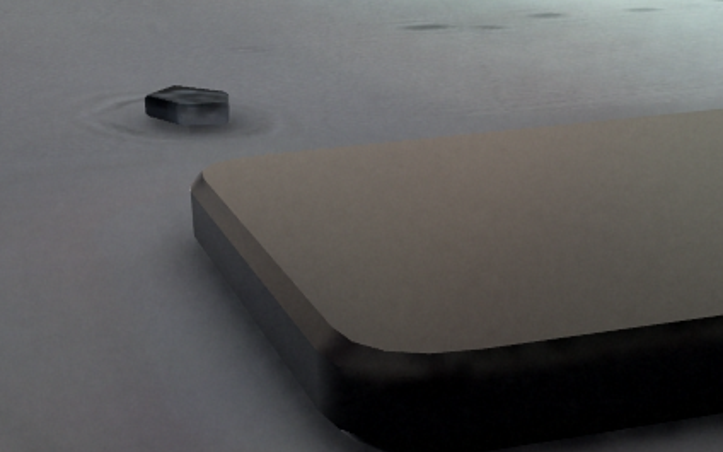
What is the distance between the black phone seen at [553, 302] and the surface at [493, 323], measured point to point, in mm? Approximately 7 mm.
How far back from the black phone seen at [553, 302] is the surface at [468, 231] along the optical axis, in mm? Looks like 20 mm.
depth of the surface at [280, 343]
I need it in mm. The depth is 117 mm.
When you look at this photo, can you tell me which of the two, the surface at [287, 159] or the surface at [336, 263], is positioned farther away from the camera that took it? The surface at [287, 159] is the more distant one.
